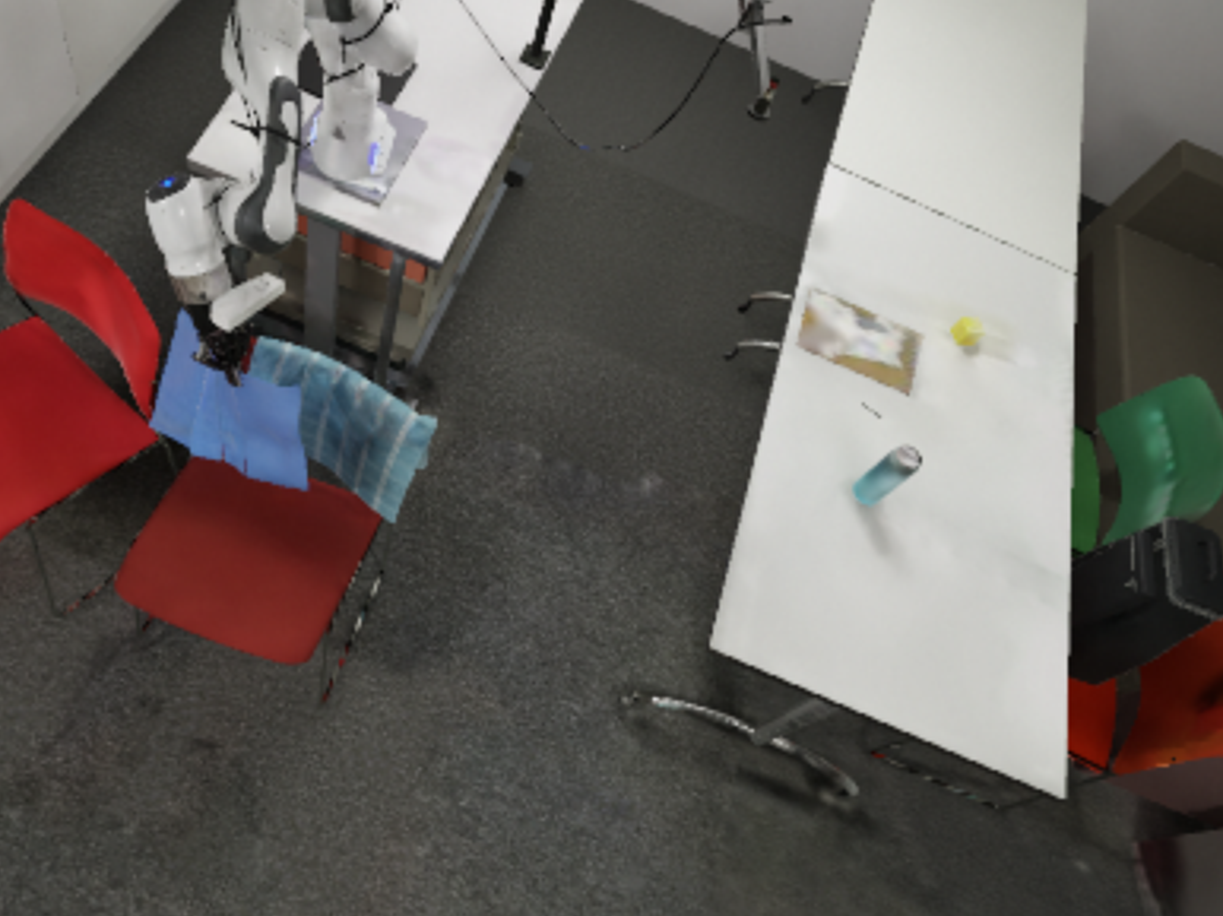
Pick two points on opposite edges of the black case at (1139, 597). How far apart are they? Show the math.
Actual size ≈ 26.3 cm
Endpoints: (1115, 539), (1162, 652)
Size in pixels = √((1162 - 1115)² + (652 - 539)²) = 122 px
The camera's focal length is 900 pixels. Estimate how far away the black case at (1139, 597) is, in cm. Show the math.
Distance = focal length × actual size / size in pixels = 900 × 26.3 / 122 = 194.0 cm
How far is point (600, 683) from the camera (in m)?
2.424
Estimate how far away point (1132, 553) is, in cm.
198.7
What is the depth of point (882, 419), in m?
2.087
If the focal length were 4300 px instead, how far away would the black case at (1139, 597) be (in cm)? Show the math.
Distance = focal length × actual size / size in pixels = 4300 × 26.3 / 122 = 927.0 cm
